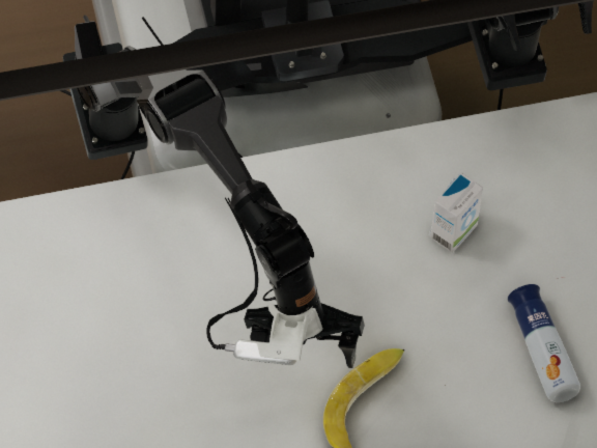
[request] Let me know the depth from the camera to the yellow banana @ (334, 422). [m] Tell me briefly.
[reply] 4.46 metres, roughly.
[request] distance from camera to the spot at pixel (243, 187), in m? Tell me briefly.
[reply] Roughly 4.21 metres from the viewpoint.
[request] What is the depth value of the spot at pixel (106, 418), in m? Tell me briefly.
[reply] Depth: 4.49 metres.
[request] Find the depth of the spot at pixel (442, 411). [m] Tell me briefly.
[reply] 4.51 metres or so.
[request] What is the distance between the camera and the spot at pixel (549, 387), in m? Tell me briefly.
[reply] Close to 4.49 metres.
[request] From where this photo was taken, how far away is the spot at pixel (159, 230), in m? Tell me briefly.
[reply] Estimated at 4.65 metres.
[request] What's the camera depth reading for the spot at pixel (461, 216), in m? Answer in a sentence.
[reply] That's 4.57 metres.
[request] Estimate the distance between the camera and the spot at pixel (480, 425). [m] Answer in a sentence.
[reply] Its depth is about 4.50 metres.
